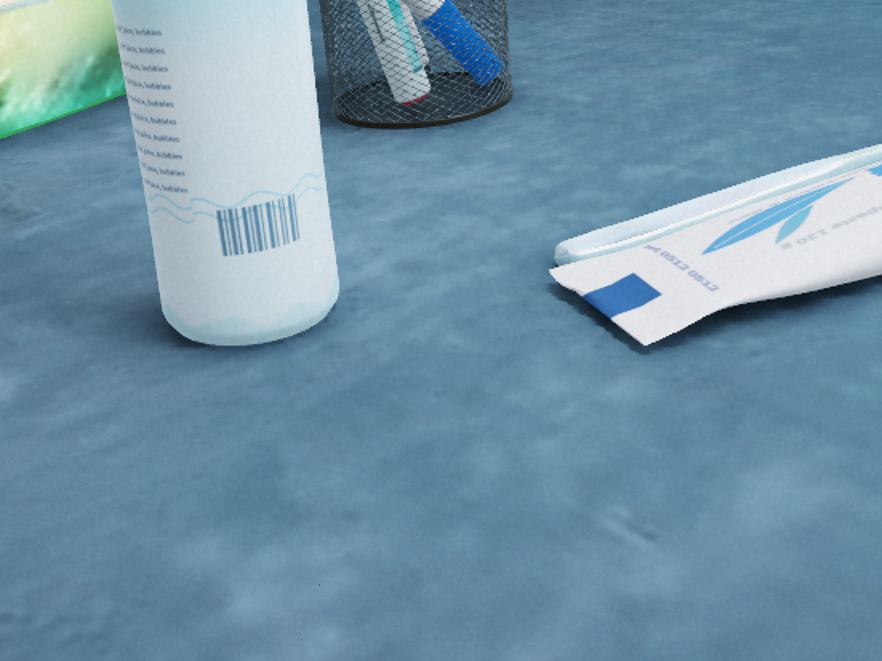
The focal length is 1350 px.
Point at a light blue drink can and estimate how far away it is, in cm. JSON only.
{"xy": [223, 284], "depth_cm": 38.9}
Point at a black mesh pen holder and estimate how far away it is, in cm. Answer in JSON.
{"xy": [432, 112], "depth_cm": 58.1}
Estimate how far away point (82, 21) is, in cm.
66.9
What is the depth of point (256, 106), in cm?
37.1
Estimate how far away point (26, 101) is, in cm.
65.8
